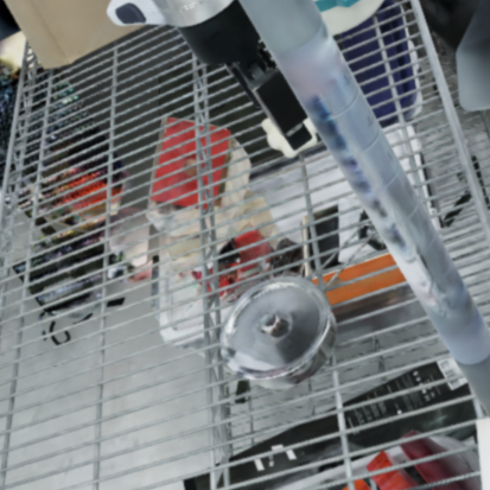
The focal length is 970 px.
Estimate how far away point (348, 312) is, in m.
1.434
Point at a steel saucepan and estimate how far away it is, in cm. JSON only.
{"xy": [303, 373], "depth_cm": 77.7}
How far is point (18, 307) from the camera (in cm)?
220.6
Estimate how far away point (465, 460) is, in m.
1.165
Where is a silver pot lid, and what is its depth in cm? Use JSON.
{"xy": [255, 347], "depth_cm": 79.8}
